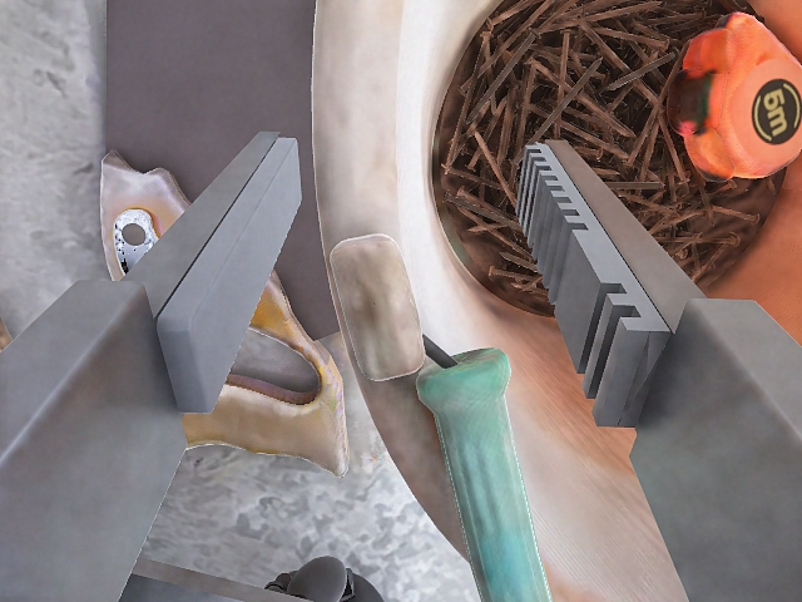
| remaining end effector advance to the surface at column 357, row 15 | 0.015 meters. |
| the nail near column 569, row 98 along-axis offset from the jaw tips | 0.173 meters. |
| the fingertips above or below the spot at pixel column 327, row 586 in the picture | Above. |
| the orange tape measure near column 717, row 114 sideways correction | Right 0.139 meters. |
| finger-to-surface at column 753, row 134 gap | 0.222 meters. |
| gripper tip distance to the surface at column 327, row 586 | 0.252 meters. |
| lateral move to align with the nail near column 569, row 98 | Right 0.074 meters. |
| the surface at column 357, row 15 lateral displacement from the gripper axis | Left 0.010 meters. |
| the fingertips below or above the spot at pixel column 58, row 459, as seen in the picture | Above. |
